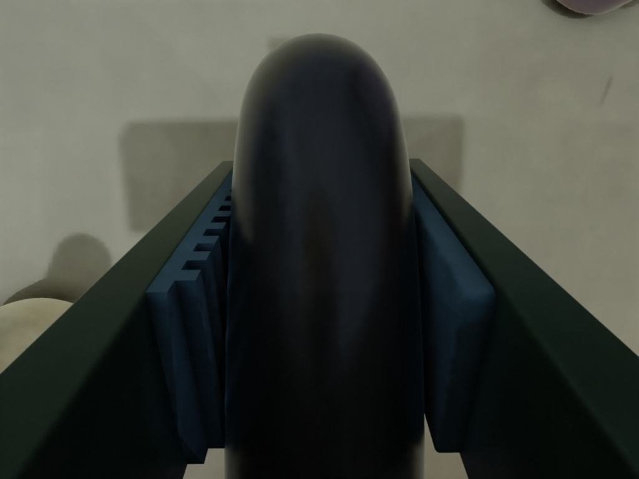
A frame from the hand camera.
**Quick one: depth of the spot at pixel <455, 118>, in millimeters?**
204 mm

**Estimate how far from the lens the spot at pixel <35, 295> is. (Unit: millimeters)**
202 mm

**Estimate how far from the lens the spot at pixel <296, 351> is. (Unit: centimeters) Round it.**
4 cm

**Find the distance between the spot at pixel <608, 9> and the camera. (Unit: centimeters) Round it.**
18 cm

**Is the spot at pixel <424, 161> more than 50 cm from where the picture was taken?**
no

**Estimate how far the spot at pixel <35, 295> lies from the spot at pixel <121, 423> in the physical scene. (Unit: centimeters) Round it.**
21 cm

